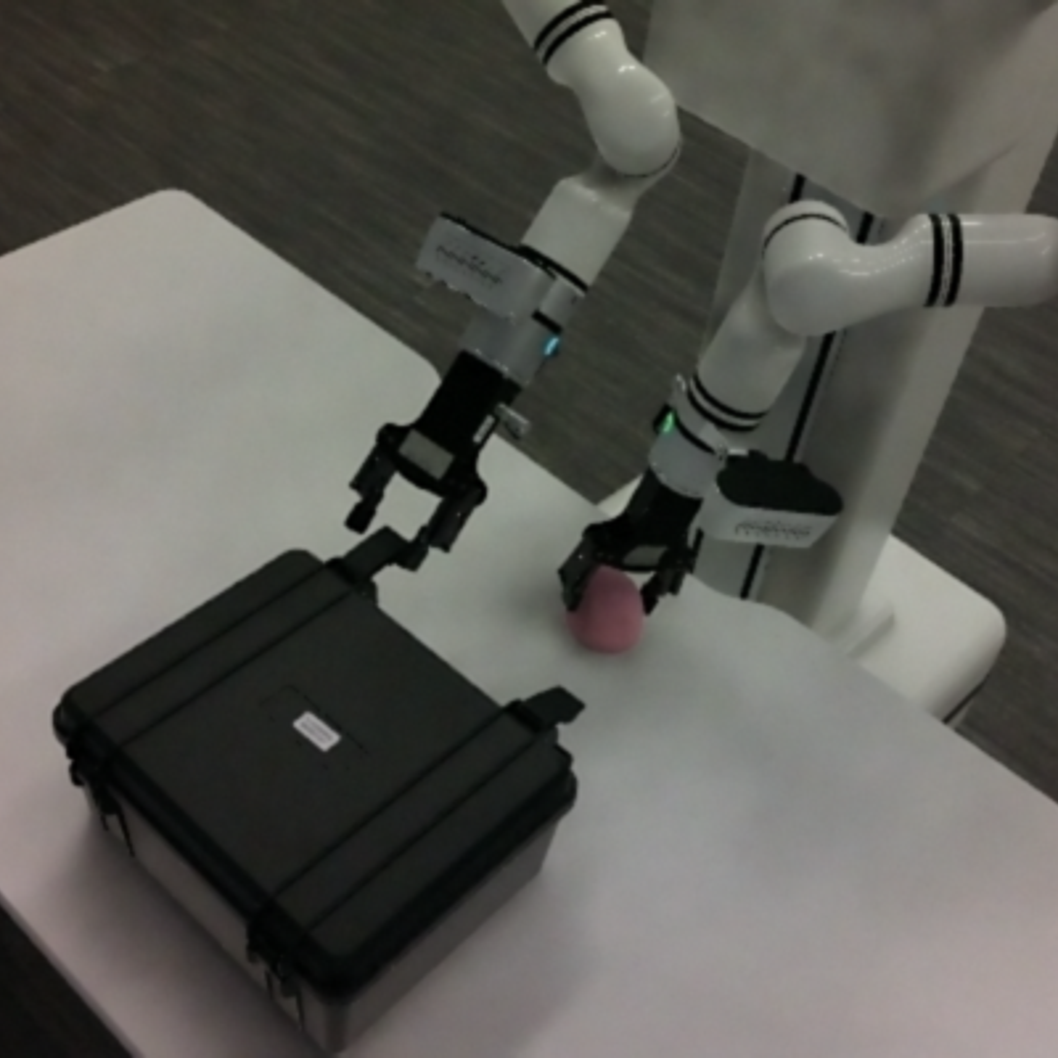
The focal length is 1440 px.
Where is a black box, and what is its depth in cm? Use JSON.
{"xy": [310, 699], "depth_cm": 91.5}
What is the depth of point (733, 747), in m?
1.083
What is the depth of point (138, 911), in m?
0.941
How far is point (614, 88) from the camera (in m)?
0.938
